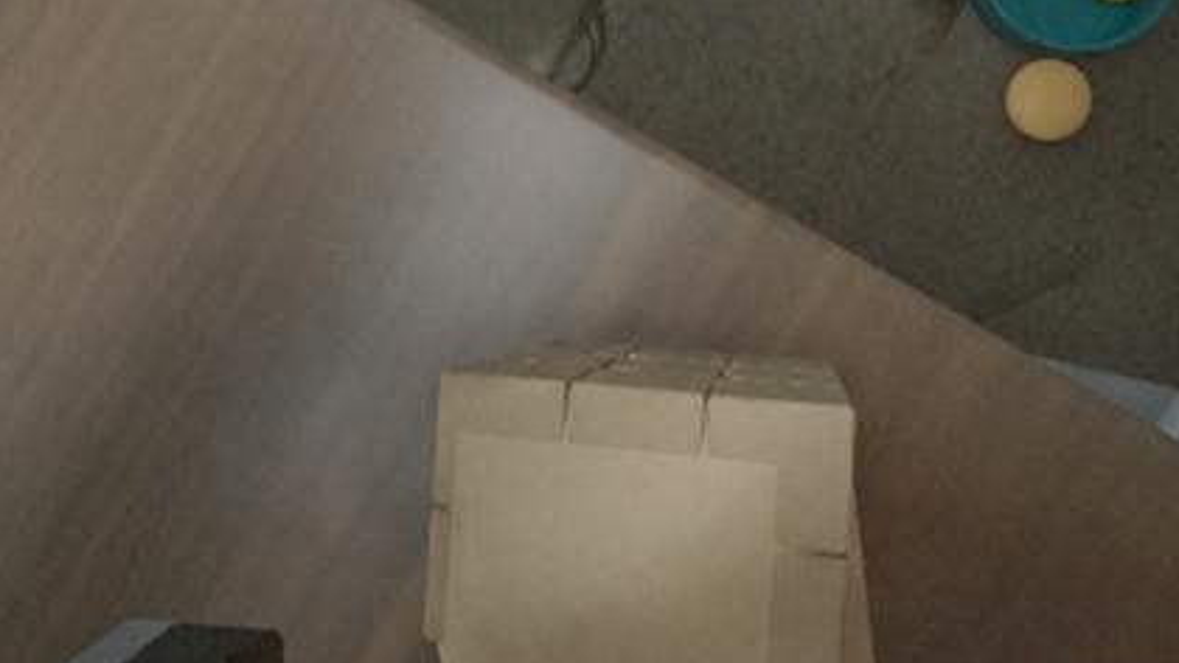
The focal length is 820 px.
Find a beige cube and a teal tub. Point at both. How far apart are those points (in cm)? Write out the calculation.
Beige cube: at (624, 577), depth ≈ 10.2 cm
Teal tub: at (1079, 21), depth ≈ 101.0 cm
Difference across the image ≈ 64.5 cm
Depth difference = 101.0 − 10.2 = 90.8 cm
Total distance = √(difference across the image² + depth difference²) = √(64.5² + 90.8²) = 111.4 cm
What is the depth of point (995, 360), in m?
0.160
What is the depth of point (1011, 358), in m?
0.160
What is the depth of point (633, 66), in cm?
104.1
